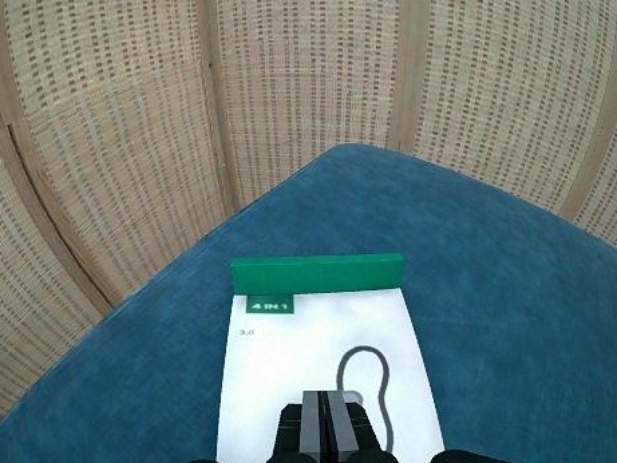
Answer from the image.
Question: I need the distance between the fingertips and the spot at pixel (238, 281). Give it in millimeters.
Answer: About 102mm.

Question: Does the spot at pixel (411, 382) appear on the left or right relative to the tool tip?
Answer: Right.

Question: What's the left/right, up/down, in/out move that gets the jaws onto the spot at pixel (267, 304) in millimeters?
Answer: Left: 30mm; up: 28mm; forward: 80mm.

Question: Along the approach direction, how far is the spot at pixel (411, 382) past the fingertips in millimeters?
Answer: About 43mm.

